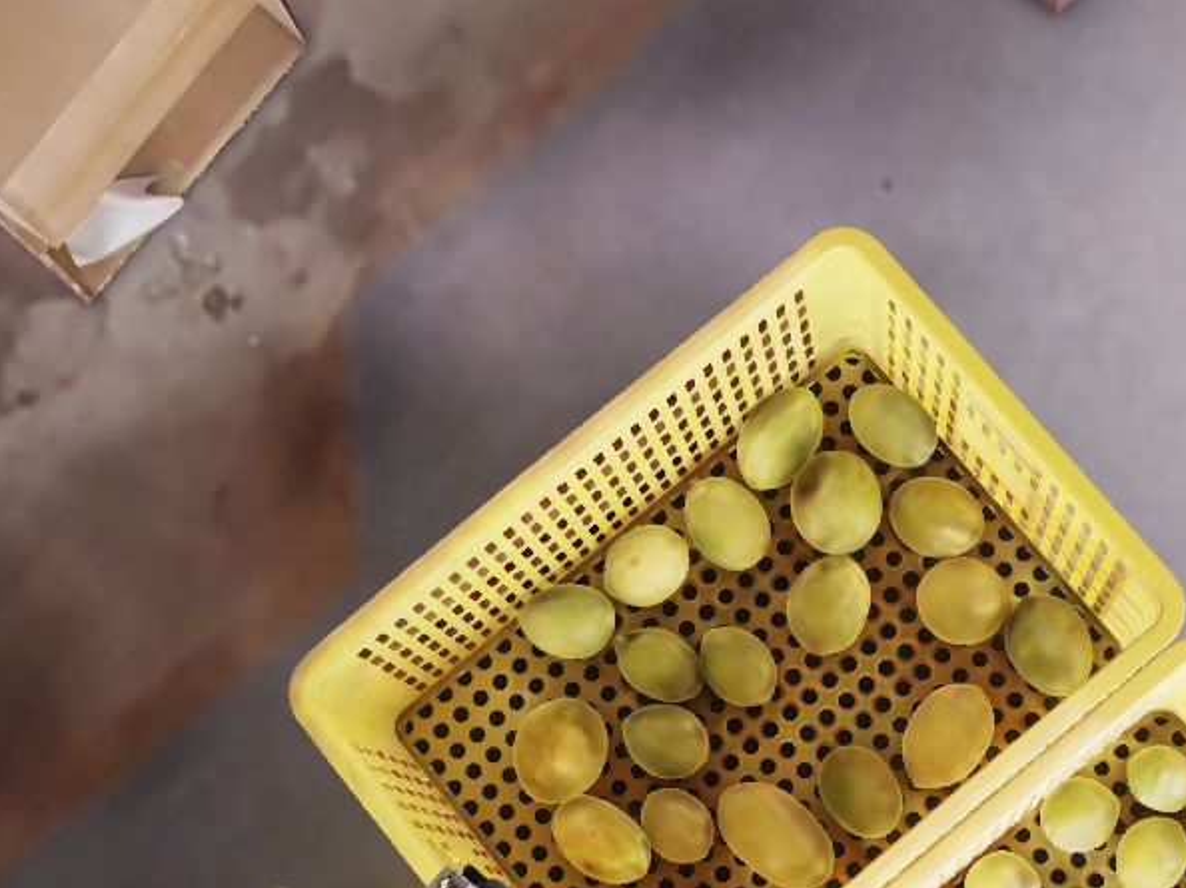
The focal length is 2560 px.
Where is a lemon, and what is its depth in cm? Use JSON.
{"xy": [619, 857], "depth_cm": 182.1}
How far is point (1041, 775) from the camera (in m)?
1.60
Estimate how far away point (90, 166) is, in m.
1.83
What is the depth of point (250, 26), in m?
2.02
